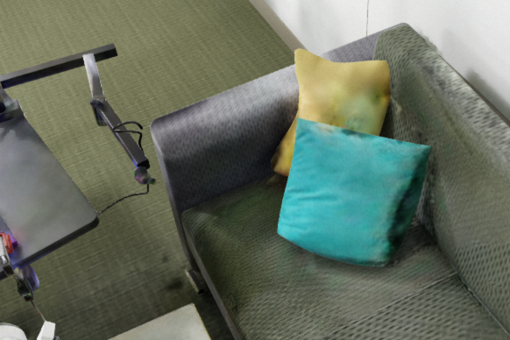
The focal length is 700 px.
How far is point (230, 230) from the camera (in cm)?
176.5
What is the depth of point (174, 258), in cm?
225.4
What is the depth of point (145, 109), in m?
2.75
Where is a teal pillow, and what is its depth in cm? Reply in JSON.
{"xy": [372, 195], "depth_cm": 159.9}
